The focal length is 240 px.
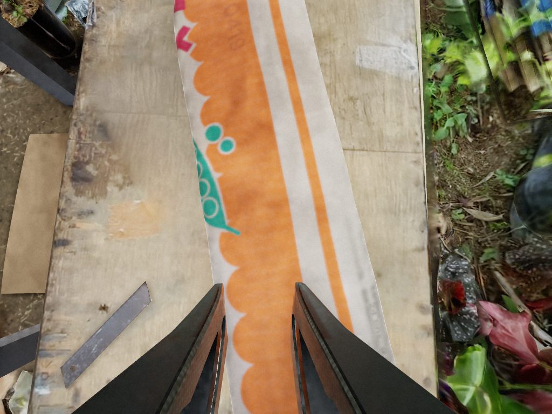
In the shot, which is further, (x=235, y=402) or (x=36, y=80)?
(x=36, y=80)

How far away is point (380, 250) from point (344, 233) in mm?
135

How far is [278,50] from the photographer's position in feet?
0.462

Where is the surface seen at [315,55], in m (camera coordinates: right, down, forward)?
(0.024, -0.092, 0.145)

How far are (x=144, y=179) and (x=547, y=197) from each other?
0.645 m

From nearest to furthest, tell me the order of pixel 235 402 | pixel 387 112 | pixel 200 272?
pixel 235 402 → pixel 200 272 → pixel 387 112

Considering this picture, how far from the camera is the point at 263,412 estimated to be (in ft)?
0.395

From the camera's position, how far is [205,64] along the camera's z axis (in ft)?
0.491

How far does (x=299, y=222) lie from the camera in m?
0.129

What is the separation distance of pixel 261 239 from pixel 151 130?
0.627 ft

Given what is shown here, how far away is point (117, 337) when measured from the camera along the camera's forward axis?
217mm

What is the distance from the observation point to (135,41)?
256 millimetres

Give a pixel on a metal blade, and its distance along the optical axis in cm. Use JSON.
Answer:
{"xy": [133, 310], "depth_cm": 21.9}

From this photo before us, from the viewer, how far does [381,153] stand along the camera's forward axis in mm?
256

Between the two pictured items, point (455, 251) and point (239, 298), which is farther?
point (455, 251)

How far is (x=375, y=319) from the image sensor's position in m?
0.123

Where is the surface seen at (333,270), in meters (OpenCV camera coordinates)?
(0.031, 0.034, 0.128)

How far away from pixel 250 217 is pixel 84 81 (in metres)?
0.259
